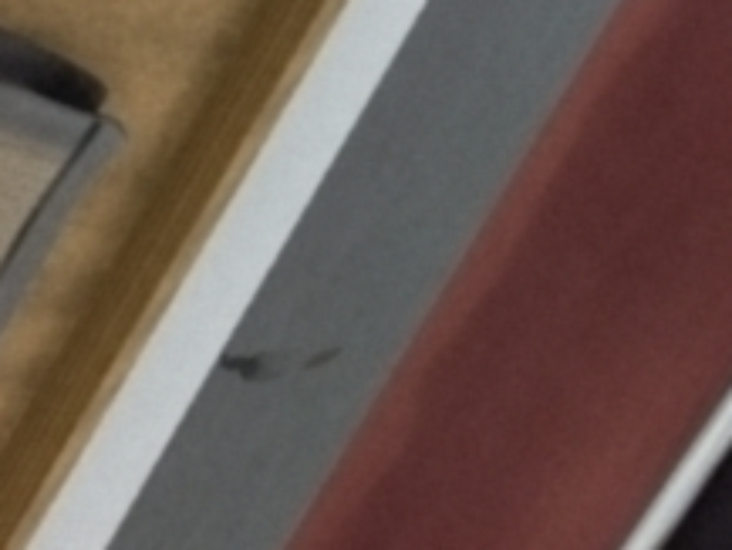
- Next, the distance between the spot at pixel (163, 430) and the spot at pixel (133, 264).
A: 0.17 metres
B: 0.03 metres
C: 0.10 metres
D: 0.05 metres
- C
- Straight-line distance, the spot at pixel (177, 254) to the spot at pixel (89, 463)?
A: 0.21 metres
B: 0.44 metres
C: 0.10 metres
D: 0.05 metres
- C
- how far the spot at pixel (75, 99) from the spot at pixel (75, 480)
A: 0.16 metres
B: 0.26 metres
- A
